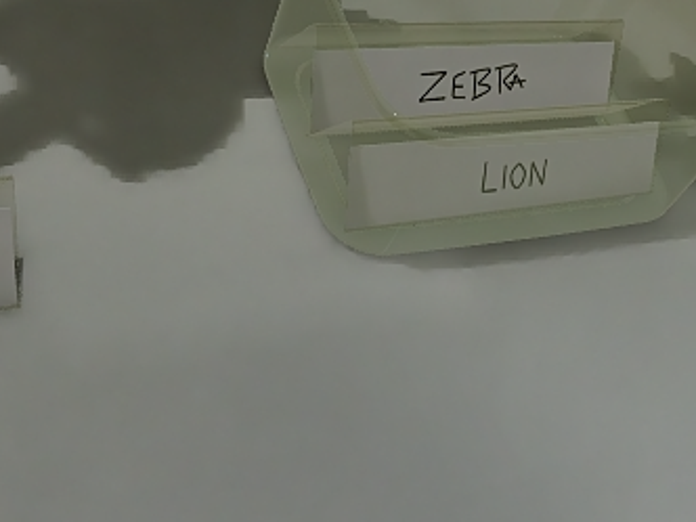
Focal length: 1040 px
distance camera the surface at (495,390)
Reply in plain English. The surface at (495,390) lies at roughly 0.482 m from the camera.
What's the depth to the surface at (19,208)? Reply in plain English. The distance from the camera to the surface at (19,208) is 0.467 m.
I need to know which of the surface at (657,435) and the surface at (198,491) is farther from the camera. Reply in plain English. Of the surface at (657,435) and the surface at (198,491), the one sitting further away is the surface at (657,435).
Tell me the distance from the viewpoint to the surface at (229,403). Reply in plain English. From the lens, the surface at (229,403) is about 0.441 m away.
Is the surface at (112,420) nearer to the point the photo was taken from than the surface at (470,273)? yes
